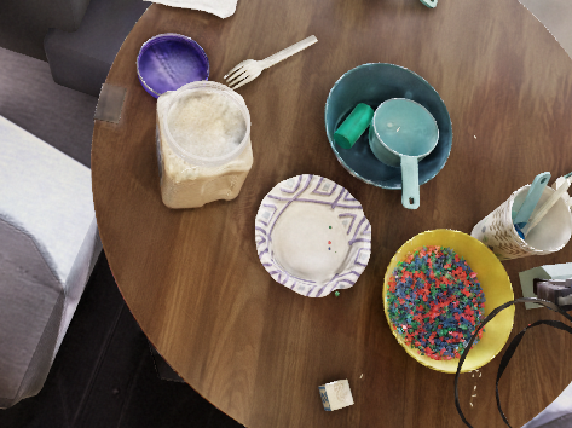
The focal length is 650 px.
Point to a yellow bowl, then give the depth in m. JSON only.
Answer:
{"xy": [490, 284], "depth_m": 0.826}

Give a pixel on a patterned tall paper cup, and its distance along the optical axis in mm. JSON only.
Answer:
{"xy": [497, 229], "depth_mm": 801}

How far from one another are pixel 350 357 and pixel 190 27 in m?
0.484

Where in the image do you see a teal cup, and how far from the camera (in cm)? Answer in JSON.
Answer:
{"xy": [412, 126], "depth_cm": 88.8}

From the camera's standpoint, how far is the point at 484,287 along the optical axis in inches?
32.80

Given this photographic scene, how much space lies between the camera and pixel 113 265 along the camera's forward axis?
0.774m

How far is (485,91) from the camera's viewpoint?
958 millimetres

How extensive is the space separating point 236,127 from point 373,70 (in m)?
0.241

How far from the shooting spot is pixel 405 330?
79.2cm

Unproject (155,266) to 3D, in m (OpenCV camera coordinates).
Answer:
(-0.156, 0.063, 0.784)

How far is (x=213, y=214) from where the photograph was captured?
817mm

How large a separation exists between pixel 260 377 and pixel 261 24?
47.8 centimetres

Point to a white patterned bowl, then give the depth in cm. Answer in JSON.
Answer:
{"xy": [327, 230], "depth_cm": 84.3}

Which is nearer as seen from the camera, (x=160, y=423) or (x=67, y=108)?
(x=67, y=108)

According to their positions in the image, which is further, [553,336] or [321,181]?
[553,336]

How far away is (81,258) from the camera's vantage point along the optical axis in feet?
4.870

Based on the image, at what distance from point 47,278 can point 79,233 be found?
0.117 metres

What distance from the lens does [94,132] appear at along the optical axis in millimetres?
813

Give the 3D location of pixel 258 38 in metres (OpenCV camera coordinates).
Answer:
(-0.038, -0.243, 0.898)

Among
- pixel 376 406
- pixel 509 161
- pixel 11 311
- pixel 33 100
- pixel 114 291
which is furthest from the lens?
pixel 114 291

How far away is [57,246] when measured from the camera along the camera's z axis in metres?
1.441
